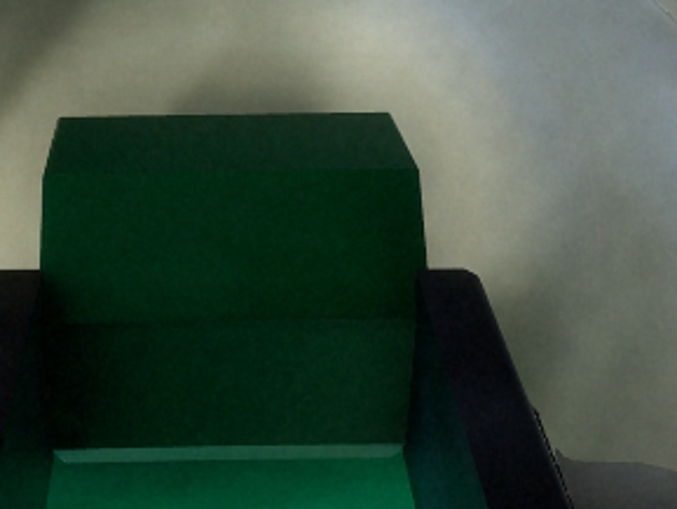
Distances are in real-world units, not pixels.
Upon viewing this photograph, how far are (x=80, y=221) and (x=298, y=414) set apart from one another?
30 millimetres

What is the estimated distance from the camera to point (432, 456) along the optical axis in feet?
0.34

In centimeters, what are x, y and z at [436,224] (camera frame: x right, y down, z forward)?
(1.4, -0.4, 16.2)

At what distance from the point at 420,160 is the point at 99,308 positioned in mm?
64

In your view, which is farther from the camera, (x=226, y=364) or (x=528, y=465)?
(x=226, y=364)

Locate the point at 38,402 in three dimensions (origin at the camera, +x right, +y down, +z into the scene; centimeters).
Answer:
(-2.9, 1.4, 10.3)

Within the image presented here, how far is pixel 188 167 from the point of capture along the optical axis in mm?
112

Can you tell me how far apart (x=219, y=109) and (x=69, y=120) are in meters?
0.03

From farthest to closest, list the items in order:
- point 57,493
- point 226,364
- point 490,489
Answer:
1. point 57,493
2. point 226,364
3. point 490,489

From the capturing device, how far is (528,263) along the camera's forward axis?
0.17 meters

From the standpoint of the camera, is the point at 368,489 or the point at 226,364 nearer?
the point at 226,364

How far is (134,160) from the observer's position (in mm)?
113

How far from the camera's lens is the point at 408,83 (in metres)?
0.15

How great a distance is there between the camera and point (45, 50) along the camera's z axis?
5.62 inches

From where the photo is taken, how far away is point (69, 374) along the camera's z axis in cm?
10.8

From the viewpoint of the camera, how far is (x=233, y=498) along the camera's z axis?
14.5 centimetres

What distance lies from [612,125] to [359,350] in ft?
0.16
